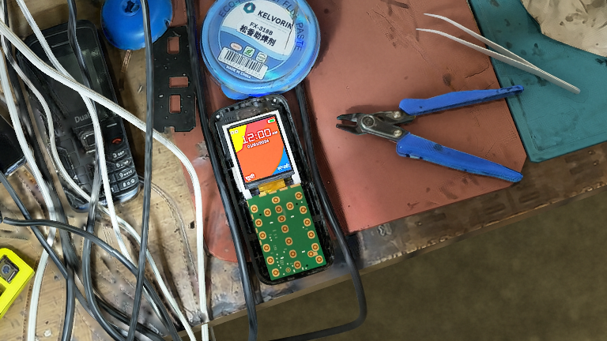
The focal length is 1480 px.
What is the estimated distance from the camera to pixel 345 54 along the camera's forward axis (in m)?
0.925

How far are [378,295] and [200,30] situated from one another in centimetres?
84.1

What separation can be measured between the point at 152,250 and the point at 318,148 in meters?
0.118

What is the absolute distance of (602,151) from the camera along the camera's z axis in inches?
35.97

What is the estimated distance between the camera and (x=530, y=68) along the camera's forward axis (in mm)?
914

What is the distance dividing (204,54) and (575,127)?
0.765ft

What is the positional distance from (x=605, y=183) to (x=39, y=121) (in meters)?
0.347

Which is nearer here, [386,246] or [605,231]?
[386,246]

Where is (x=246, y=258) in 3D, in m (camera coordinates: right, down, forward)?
(-0.034, 0.053, 0.887)

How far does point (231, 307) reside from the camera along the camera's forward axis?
883mm

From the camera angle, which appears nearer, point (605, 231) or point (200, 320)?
point (200, 320)

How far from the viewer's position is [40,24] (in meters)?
0.934

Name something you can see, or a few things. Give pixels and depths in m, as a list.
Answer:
- blue handled cutting pliers (451, 159): 0.898 m
- black plate (161, 119): 0.909 m
- black phone (283, 170): 0.887 m
- black cable (362, 312): 0.913 m

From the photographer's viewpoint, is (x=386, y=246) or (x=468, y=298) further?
(x=468, y=298)

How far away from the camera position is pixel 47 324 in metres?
0.879

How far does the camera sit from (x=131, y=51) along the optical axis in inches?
36.58

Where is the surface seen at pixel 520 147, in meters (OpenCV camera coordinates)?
(0.133, -0.014, 0.909)

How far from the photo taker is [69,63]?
35.82 inches
